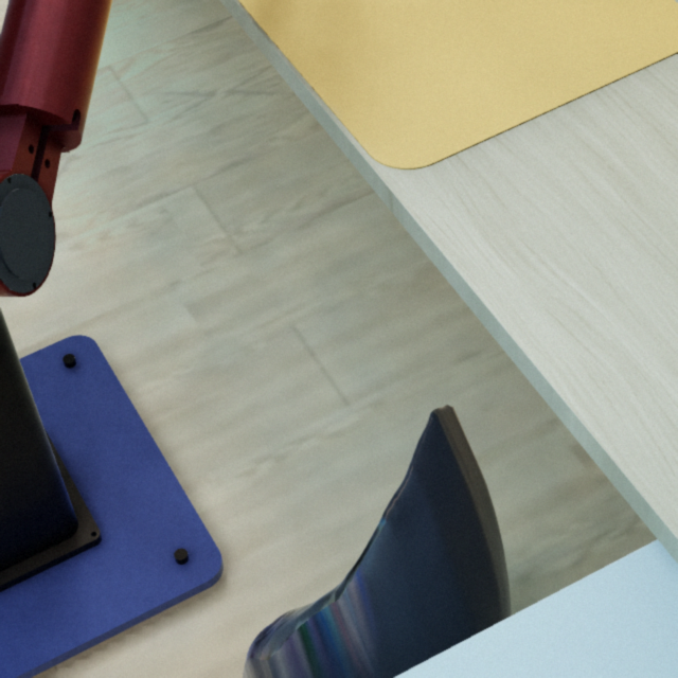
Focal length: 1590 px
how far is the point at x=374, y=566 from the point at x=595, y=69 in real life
About 1.5 ft.
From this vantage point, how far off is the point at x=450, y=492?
About 4.7 ft.
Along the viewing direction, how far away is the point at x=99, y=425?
About 6.4 ft.
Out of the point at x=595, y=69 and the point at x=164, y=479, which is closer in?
The point at x=595, y=69.
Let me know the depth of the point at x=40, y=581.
About 6.0 ft.
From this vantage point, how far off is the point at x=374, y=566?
About 4.5 ft.
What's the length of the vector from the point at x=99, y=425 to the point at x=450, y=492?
About 2.2 ft.
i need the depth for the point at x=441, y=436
About 4.7 ft.
